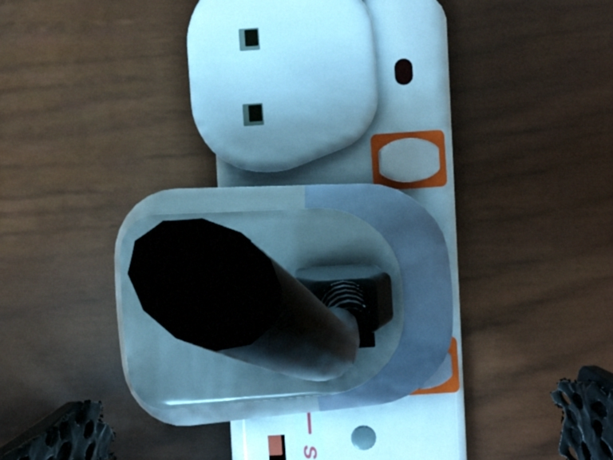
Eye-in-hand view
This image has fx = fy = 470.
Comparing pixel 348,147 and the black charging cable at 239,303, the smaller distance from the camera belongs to the black charging cable at 239,303.
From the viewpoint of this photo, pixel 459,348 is 13 cm away.
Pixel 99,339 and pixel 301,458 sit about 7 cm from each other.
